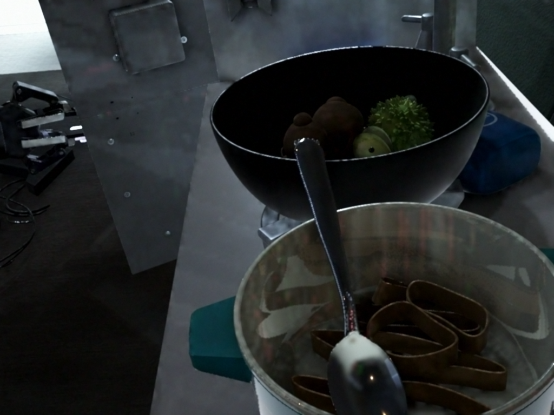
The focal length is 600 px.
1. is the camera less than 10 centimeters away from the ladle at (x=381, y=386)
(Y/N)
N
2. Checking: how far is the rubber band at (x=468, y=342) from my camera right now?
25.5 centimeters
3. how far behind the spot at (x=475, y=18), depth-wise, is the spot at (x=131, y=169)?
29.9 centimeters
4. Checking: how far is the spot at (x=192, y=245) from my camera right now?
42.5 centimeters
